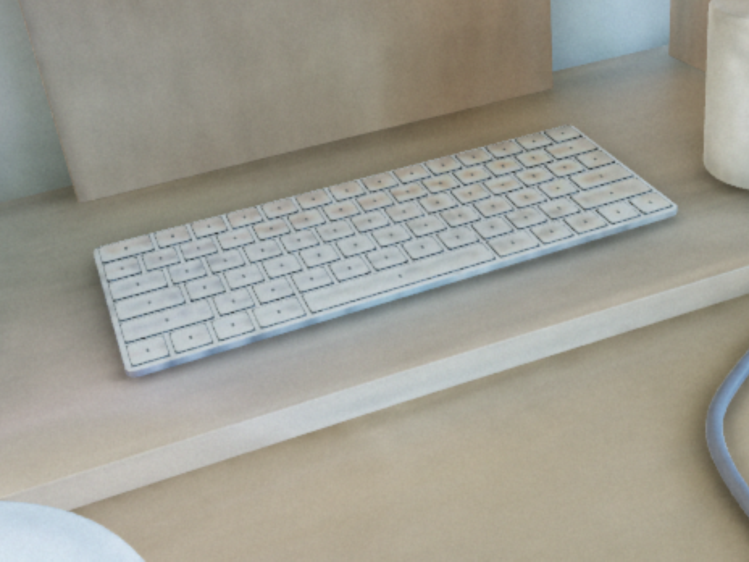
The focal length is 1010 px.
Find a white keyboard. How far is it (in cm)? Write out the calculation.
Pixel: (307, 268)
Endpoints: (110, 314), (631, 170)
Apparent size = sqrt((631 - 110)^2 + (314 - 170)^2) = 541 px
Real size: about 27.1 cm
Distance = focal length * real size / apparent size = 1010 * 27.1 / 541 = 50.6 cm
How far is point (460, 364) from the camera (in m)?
0.422
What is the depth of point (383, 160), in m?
0.590
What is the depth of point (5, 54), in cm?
58.6
